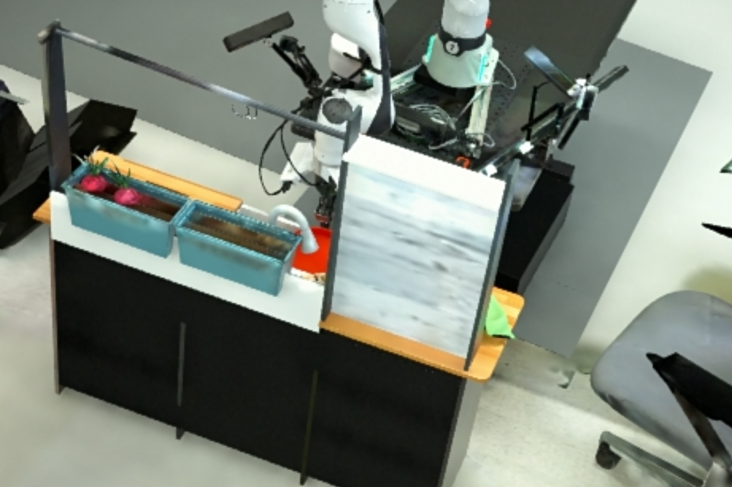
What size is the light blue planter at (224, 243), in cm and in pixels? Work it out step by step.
Actual size ≈ 26.9 cm
Edge pixels: (173, 225), (292, 267)
Size in the image = √((292 − 173)² + (267 − 225)²) = 126 px
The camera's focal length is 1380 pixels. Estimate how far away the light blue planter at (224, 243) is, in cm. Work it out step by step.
Distance from the camera = focal length × actual size ÷ size in the image = 1380 × 26.9 ÷ 126 = 294.6 cm
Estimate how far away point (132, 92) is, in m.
4.520
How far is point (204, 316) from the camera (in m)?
3.188
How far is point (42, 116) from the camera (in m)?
4.352
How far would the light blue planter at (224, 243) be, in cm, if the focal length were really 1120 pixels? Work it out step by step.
Distance from the camera = focal length × actual size ÷ size in the image = 1120 × 26.9 ÷ 126 = 239.1 cm
